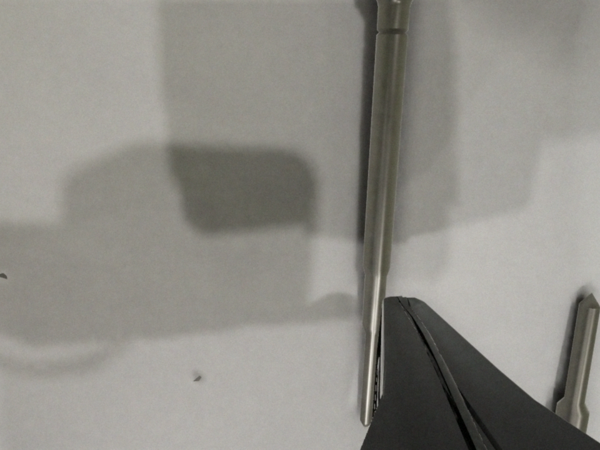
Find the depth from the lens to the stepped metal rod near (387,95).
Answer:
I'd say 9.7 centimetres.
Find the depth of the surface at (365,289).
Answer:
I'd say 11.0 centimetres.
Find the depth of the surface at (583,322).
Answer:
I'd say 11.7 centimetres.
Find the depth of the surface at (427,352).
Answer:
I'd say 6.8 centimetres.
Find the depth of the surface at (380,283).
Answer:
I'd say 10.8 centimetres.
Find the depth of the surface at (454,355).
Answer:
I'd say 6.8 centimetres.
